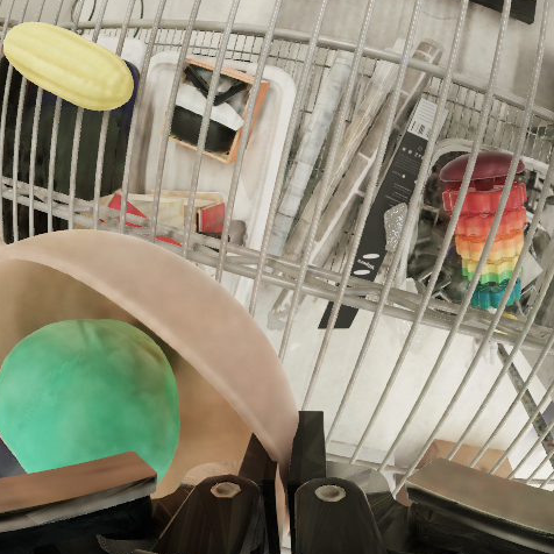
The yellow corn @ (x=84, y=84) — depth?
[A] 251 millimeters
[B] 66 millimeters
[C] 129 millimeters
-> [C] 129 millimeters
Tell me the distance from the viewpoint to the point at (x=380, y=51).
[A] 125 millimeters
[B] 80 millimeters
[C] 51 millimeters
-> [A] 125 millimeters
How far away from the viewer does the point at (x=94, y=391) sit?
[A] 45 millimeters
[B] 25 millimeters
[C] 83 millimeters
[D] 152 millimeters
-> [C] 83 millimeters
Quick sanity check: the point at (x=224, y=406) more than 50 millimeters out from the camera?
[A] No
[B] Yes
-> [B] Yes
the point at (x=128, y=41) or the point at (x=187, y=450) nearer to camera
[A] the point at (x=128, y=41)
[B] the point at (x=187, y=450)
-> [B] the point at (x=187, y=450)
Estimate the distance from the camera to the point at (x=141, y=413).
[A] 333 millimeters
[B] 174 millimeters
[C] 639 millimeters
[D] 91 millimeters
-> [D] 91 millimeters
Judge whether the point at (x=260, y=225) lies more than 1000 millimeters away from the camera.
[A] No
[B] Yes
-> [A] No
